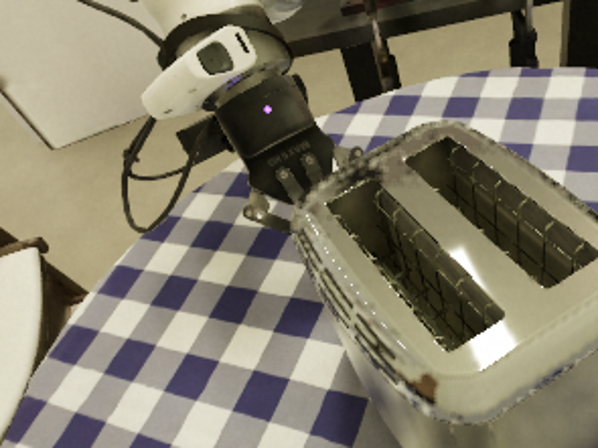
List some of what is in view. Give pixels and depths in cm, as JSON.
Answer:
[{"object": "chair", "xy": [7, 311], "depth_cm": 98.1}, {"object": "silver toaster", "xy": [524, 371], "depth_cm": 22.6}]

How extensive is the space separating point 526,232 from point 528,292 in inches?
3.20

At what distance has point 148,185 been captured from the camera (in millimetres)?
2252

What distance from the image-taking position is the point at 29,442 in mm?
537

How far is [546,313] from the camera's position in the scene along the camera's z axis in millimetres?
235

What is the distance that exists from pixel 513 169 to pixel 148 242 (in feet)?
1.63

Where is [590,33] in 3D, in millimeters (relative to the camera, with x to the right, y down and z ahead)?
(614, -395, 1108)

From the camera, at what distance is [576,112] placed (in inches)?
24.02

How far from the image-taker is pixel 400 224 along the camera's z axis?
349 mm

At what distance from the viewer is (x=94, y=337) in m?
0.61

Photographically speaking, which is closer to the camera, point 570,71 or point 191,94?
point 191,94

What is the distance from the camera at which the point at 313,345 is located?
0.50 metres

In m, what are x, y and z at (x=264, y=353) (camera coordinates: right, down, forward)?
(-0.030, 0.127, 0.516)

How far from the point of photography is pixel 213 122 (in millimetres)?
496

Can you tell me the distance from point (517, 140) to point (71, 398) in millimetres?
549

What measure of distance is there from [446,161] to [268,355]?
10.14 inches
